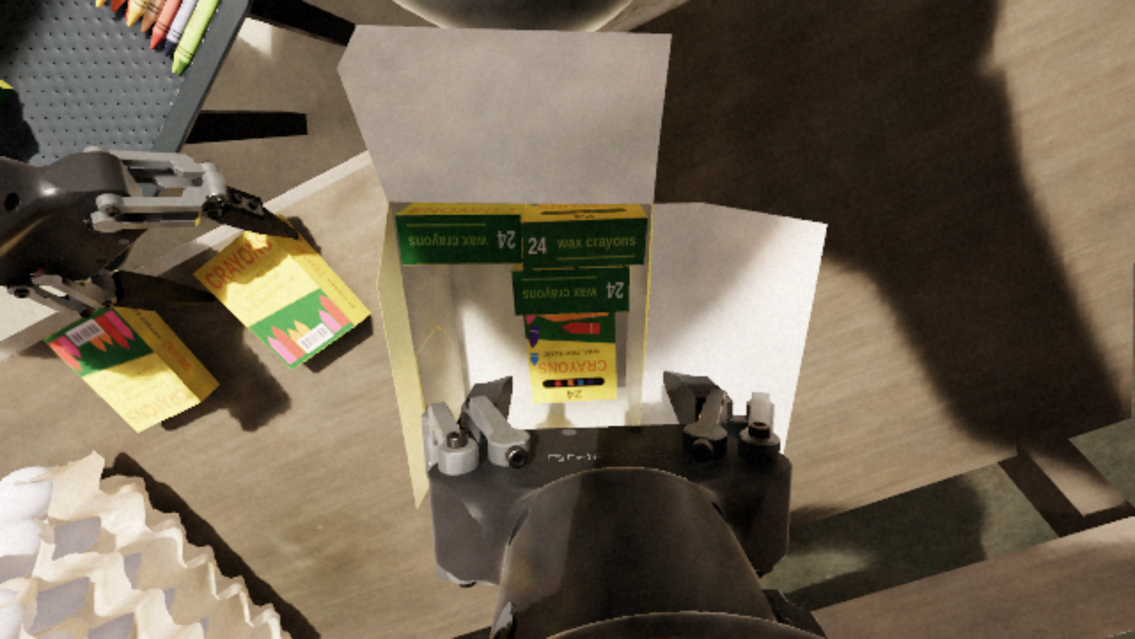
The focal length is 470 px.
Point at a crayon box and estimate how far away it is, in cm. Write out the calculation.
Location: (279, 299)
Opposite edges: (246, 325), (320, 258)
Apparent size = sqrt((320 - 246)^2 + (325 - 258)^2) = 100 px
Physical size: about 7.4 cm
Distance from the camera = focal length * physical size / apparent size = 470 * 7.4 / 100 = 34.8 cm
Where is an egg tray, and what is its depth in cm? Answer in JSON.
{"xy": [195, 599], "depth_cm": 43.9}
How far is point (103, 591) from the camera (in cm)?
36.5
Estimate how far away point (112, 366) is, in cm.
36.8
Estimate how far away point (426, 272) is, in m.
0.313
